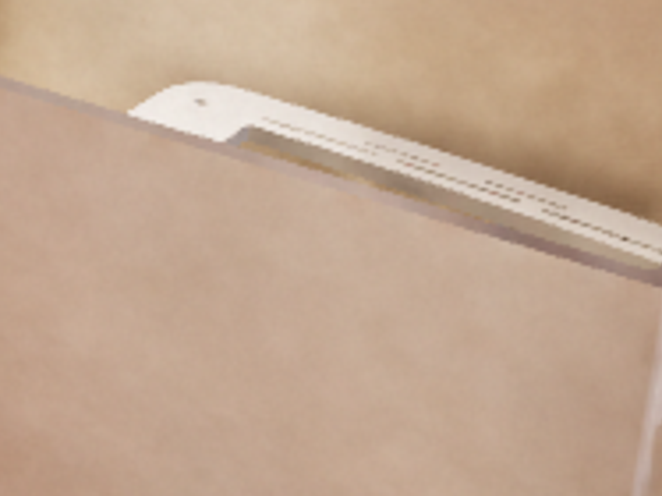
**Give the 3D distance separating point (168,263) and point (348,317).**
2.1 cm

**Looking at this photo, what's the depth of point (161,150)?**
17.5 cm

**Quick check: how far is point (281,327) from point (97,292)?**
2.3 cm

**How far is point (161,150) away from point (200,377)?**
2.7 cm

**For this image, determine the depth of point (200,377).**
18.9 cm

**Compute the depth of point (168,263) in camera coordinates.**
18.3 cm

